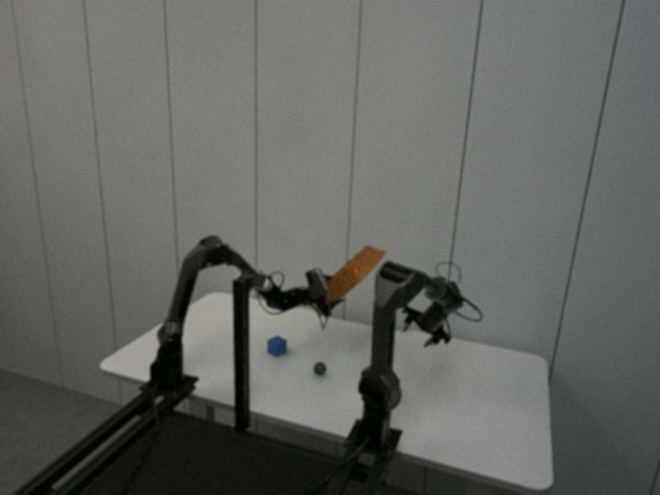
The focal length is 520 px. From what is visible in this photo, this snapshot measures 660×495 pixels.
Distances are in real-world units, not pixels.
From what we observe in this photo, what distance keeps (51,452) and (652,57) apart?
278.0 centimetres

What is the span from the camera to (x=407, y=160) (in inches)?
72.67

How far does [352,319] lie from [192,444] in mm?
942

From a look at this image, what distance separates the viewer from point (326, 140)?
1.93 metres

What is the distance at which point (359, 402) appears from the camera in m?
1.54

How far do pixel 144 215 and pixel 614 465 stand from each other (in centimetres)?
212.0

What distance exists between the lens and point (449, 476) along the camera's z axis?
7.031 ft

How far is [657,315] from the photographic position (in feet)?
5.57

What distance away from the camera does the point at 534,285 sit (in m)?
1.81

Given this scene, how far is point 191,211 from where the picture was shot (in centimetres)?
223.2

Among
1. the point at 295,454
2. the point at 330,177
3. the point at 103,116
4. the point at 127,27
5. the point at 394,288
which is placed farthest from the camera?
the point at 103,116

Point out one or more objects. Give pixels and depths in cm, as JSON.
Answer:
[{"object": "brown wicker basket", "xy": [352, 277], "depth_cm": 160.6}]

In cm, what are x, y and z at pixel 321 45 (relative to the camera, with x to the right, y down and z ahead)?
(-3.1, -71.2, 184.2)

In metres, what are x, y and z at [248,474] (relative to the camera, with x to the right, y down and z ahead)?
(-0.188, 0.521, 1.196)

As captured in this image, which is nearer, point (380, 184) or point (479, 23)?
point (479, 23)

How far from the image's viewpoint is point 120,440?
125.9 cm

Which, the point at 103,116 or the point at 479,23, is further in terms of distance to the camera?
the point at 103,116

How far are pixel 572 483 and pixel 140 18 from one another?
8.024 feet
